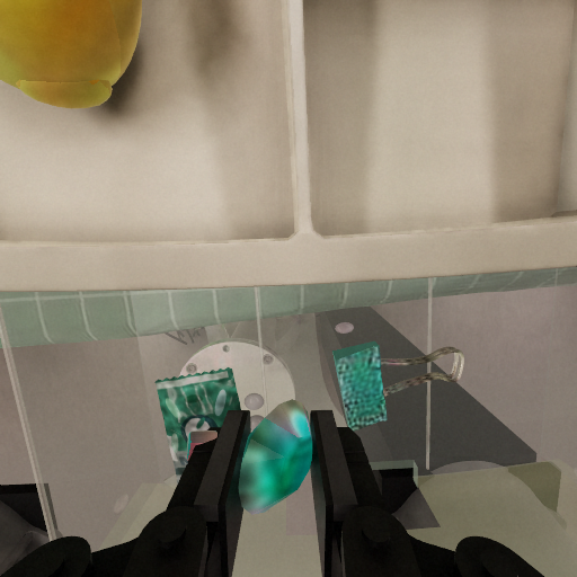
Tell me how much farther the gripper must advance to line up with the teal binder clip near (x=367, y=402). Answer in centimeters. 3.8
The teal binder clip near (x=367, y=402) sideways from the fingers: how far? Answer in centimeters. right: 3.7
